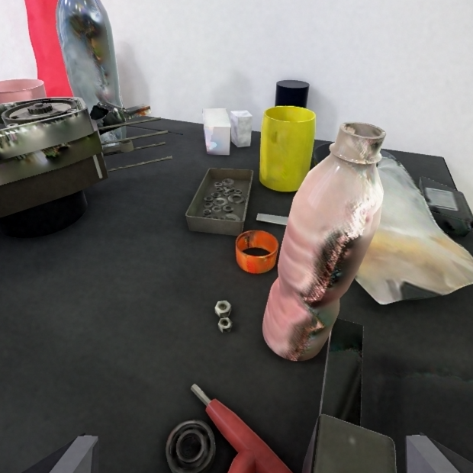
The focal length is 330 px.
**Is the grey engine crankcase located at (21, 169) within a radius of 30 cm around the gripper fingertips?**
No.

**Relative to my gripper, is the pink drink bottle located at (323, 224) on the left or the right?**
Right.

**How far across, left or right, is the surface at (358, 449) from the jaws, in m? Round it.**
Right: 0.06 m.

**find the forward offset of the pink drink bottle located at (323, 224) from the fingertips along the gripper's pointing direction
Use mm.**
84 mm.

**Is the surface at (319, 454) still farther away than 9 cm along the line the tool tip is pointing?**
No.

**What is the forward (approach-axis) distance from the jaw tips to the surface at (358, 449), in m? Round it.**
0.06 m.

